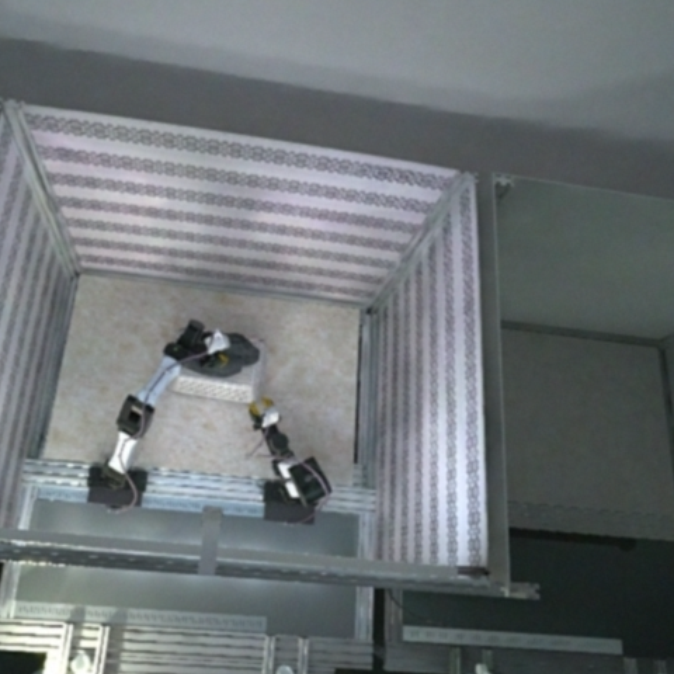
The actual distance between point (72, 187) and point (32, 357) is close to 0.60 m.
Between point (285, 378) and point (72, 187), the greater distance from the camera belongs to point (285, 378).
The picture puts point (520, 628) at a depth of 2.34 m.
